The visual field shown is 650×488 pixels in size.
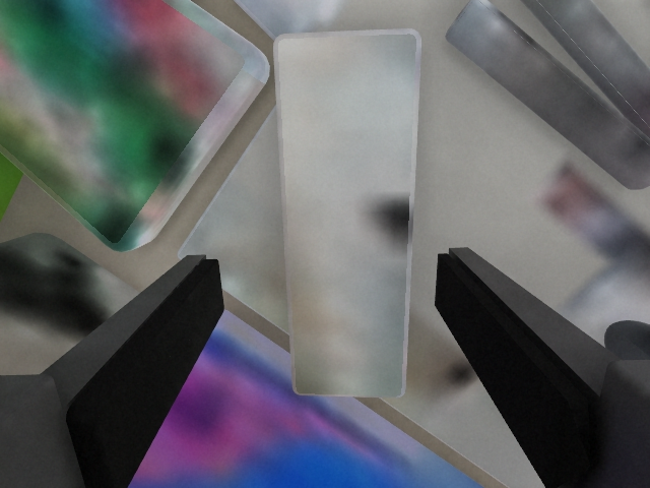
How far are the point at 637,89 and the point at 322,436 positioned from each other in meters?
0.13

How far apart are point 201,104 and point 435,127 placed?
66mm

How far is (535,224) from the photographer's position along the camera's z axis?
11.4cm

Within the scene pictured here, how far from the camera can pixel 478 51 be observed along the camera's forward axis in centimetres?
9.3

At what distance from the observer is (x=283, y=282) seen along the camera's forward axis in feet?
0.41

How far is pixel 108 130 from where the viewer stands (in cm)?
10.2

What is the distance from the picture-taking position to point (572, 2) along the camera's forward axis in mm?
88

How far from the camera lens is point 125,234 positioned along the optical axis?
4.42 inches

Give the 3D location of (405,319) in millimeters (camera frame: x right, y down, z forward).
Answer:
(24, 22, 109)

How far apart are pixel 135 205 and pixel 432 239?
0.09 metres

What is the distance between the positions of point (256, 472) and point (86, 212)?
3.37 inches

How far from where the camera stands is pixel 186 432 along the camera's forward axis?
0.280 ft

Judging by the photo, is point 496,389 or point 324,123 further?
point 324,123

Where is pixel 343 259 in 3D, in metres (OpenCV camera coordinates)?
(0.005, 0.004, 0.105)

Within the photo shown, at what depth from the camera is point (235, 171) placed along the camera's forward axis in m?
0.12

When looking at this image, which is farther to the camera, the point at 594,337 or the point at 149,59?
the point at 594,337

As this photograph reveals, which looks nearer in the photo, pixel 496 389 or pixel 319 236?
pixel 496 389
